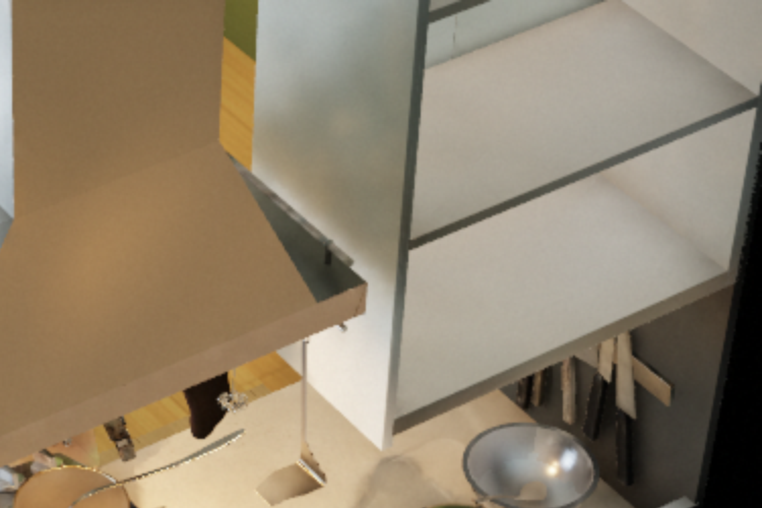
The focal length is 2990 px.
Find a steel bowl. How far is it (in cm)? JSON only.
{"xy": [484, 468], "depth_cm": 465.1}
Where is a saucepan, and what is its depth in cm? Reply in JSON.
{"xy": [51, 498], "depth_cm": 450.1}
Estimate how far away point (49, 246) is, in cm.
338.7
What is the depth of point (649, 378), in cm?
446.5
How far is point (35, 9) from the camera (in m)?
3.172
